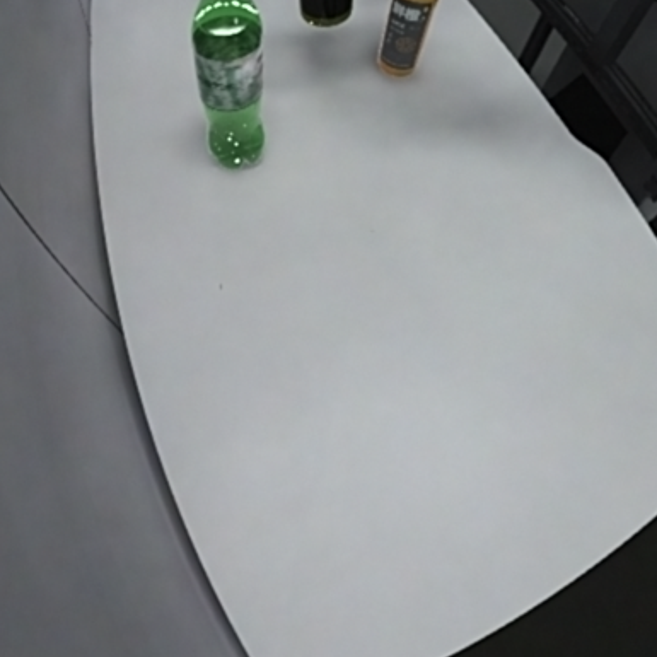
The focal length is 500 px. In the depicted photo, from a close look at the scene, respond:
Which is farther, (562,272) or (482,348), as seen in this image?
(562,272)

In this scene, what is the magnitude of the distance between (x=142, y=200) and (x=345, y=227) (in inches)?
8.47

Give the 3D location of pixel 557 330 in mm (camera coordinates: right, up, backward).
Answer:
(230, -8, -467)

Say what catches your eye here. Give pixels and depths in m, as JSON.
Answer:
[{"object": "green soda bottle", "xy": [236, 115], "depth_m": 0.412}]

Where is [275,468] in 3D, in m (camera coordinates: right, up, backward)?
(-0.047, -0.120, -0.415)

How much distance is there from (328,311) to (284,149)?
0.190 m

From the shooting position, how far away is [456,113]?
547mm

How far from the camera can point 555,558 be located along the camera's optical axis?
0.397 meters

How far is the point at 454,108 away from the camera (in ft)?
1.802

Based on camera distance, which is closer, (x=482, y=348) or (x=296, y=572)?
(x=296, y=572)

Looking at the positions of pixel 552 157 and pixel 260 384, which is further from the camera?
pixel 552 157

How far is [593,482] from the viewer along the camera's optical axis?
1.378 ft

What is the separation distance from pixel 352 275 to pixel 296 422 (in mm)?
149

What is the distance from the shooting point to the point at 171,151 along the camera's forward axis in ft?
1.652

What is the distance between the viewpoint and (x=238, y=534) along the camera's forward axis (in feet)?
1.299

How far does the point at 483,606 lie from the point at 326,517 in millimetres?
160

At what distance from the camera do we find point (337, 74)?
0.553 meters

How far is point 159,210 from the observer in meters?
0.481
